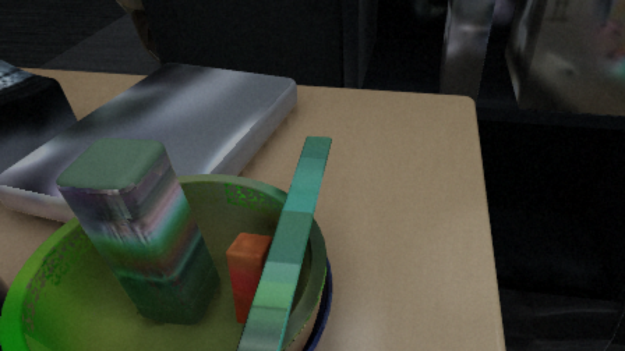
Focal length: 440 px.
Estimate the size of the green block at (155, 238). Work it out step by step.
True span ≈ 10.3 cm
Endpoints: (94, 142), (204, 314)
Apparent span = sqrt((204 - 94)^2 + (314 - 142)^2) = 204 px
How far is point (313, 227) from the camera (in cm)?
23.2
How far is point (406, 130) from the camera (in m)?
0.418
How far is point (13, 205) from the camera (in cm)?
32.0
